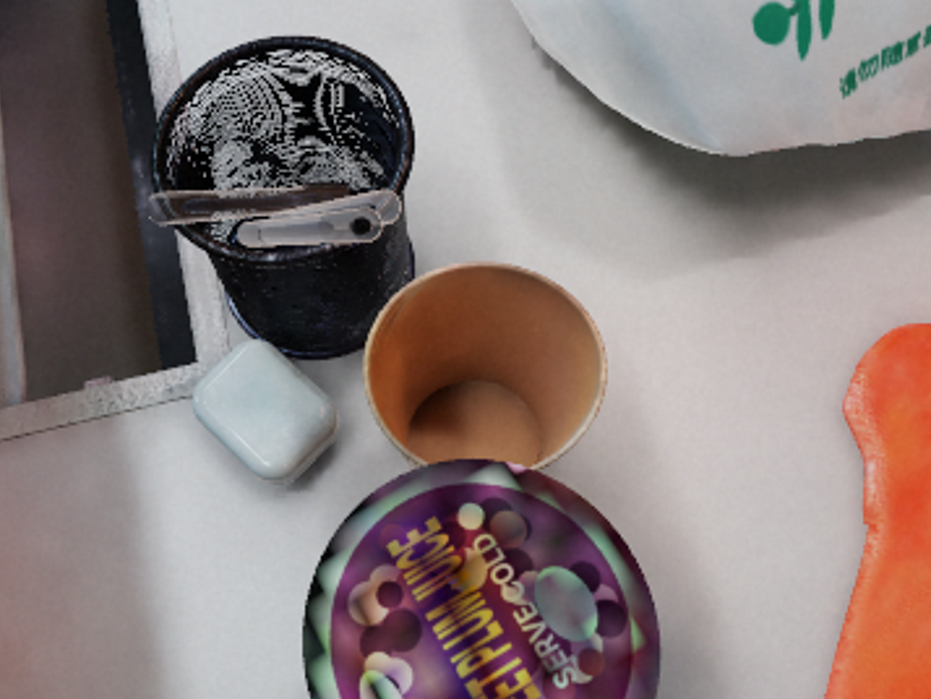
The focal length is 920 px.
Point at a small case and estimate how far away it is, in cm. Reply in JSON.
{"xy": [241, 410], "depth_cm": 37.0}
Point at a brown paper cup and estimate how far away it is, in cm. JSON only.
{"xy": [488, 387], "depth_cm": 37.9}
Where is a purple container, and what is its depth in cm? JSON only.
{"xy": [457, 580], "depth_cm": 24.9}
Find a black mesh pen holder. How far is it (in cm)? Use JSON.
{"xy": [285, 290], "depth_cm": 33.5}
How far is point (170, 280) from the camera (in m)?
0.415
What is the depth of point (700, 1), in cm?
31.3
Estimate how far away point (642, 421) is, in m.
0.375
